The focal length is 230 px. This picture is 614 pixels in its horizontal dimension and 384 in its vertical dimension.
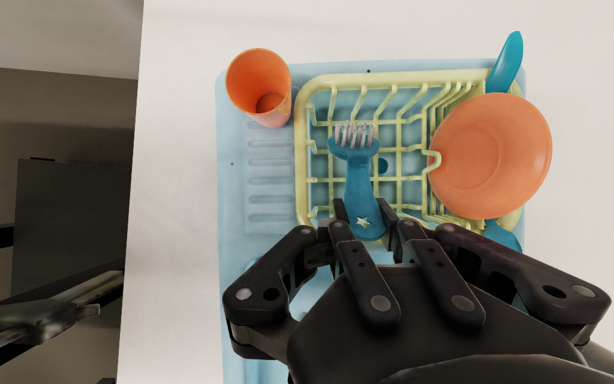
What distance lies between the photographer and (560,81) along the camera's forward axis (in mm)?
283

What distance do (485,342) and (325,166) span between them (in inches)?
8.02

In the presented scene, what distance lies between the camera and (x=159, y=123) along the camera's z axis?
30.1cm

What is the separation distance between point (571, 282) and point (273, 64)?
7.04 inches

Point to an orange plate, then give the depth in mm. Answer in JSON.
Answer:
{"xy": [476, 165], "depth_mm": 173}

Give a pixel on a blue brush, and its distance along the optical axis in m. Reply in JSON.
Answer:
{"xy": [357, 153], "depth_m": 0.160}

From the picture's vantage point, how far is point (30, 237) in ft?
2.584

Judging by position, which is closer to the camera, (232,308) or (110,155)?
(232,308)

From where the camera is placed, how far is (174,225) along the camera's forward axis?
304 mm

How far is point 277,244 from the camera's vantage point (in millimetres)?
108

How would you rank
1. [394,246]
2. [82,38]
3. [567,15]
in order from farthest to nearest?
[82,38] > [567,15] > [394,246]

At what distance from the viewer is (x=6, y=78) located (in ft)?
3.224

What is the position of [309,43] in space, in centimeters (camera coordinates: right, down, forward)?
(0.3, -19.1, 29.2)

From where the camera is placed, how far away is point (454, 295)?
7.2 centimetres

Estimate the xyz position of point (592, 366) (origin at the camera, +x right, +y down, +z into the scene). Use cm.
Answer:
(13.1, 8.0, 10.4)

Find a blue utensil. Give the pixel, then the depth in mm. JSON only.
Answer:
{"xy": [509, 62], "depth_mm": 167}

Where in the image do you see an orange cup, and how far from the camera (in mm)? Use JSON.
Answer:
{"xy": [251, 83], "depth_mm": 168}

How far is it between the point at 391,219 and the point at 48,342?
162.5 centimetres

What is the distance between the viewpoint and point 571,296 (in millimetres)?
75

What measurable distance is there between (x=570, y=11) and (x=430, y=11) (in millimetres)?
171

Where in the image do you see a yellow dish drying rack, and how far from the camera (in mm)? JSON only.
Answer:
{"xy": [318, 84], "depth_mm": 185}

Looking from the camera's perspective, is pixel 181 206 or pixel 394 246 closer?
pixel 394 246
